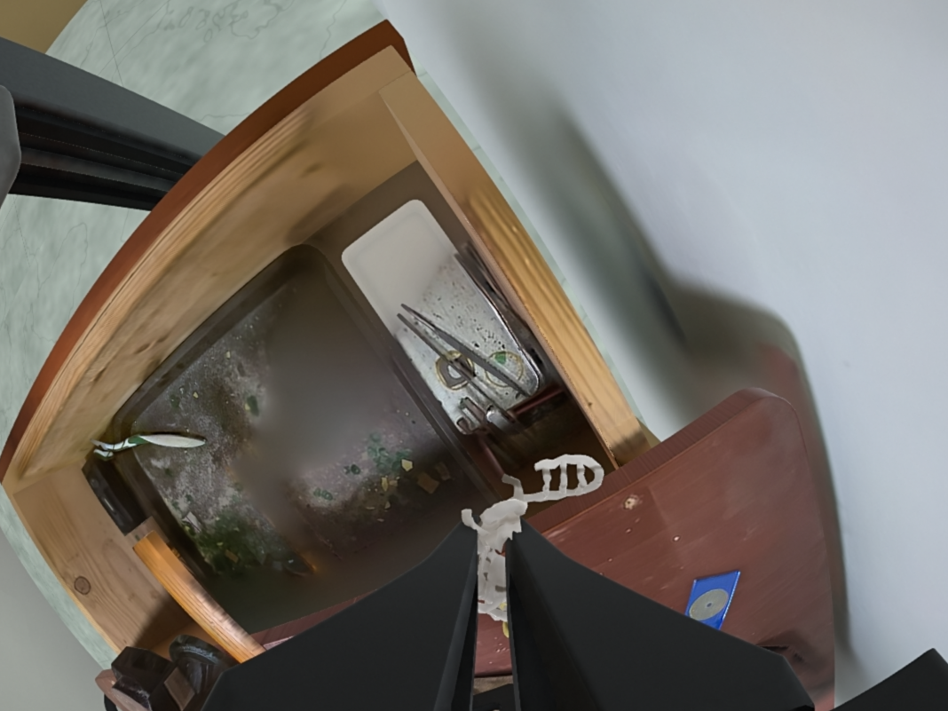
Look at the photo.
In gripper-forward terms, how far away is the blue packet @ [708, 611] from the tips in mm?
72 mm
Please report the distance between the lens and the wooden bench pin @ [201, 603]. I need it in mm.
202 mm
Horizontally speaking, is the blue packet @ [708, 611] right of the tool tip?
yep
how far left-right is the wooden bench pin @ [201, 603] relative to the hand
I need it in mm.
181 mm to the left
